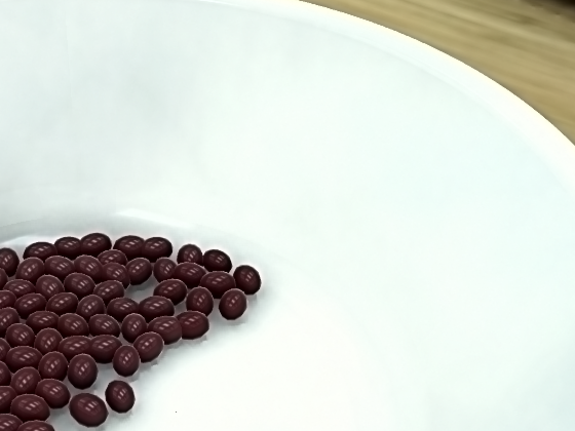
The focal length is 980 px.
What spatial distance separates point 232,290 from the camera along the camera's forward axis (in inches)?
7.28

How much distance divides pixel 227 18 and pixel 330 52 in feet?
0.073

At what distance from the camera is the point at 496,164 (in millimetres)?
168

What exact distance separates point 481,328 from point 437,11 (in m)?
0.174

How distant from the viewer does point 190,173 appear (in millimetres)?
202

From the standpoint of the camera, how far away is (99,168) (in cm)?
20.2

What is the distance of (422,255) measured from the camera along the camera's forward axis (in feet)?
0.576

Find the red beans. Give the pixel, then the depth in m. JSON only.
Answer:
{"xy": [51, 351], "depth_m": 0.171}

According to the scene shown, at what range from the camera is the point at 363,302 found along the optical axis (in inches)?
7.20

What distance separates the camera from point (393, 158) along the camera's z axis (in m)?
0.184

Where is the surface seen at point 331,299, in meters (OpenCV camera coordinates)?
(0.008, 0.016, 0.187)

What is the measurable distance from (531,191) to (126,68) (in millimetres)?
85

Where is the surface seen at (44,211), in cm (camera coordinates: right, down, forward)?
(-5.0, -0.1, 19.9)

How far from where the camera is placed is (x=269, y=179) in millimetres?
197
